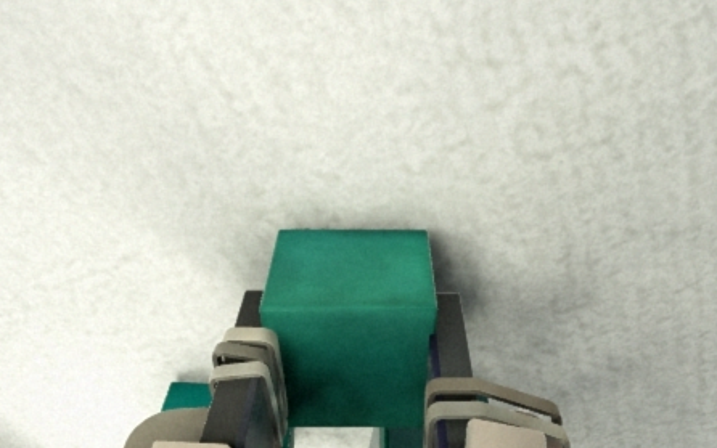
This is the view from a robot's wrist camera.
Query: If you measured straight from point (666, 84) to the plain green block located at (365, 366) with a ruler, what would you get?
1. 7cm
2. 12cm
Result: 1.
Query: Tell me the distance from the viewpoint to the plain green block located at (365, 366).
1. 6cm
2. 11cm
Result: 2.
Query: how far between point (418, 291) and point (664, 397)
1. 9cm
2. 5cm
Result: 1.
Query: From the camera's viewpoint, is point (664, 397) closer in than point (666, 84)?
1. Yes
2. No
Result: 2.
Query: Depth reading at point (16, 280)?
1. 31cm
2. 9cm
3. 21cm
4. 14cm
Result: 4.
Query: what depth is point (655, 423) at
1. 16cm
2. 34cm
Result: 1.
